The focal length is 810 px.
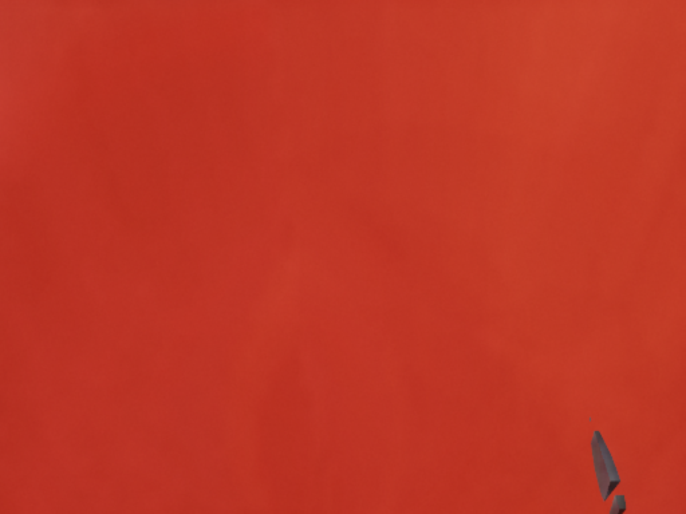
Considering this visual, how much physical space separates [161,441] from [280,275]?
3.0cm

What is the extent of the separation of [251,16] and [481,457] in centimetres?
7.4

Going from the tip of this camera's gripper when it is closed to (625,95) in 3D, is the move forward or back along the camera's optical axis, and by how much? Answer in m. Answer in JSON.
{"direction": "back", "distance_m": 0.025}

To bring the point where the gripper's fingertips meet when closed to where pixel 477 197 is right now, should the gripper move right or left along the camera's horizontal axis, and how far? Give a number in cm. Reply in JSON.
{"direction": "right", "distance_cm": 1.9}

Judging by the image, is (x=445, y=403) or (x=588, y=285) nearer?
(x=588, y=285)

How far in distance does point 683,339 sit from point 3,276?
0.074 m

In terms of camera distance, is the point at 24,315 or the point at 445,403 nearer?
the point at 24,315

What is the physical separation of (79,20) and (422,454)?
85mm

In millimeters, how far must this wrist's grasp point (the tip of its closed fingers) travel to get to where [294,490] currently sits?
29

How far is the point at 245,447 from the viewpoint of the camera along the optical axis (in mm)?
132

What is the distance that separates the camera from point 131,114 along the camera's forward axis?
9.8 centimetres

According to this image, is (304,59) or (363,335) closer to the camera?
(304,59)

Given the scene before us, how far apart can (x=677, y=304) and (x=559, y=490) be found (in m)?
0.036

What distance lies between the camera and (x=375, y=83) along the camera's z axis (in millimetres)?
104

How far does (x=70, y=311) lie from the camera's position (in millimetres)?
102

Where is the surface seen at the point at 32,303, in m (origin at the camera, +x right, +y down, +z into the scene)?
(-0.036, 0.005, 0.095)

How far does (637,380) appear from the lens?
0.320 feet

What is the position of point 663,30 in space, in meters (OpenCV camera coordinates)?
(0.031, -0.022, 0.080)

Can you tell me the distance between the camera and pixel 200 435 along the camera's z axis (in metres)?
0.126

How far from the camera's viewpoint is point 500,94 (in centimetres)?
9.9

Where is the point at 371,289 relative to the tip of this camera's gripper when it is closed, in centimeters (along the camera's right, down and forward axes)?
(0.5, -1.9, 1.4)

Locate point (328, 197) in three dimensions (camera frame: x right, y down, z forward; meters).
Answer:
(-0.002, -0.009, 0.118)

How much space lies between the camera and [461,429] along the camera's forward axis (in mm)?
128

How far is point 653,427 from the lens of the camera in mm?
93
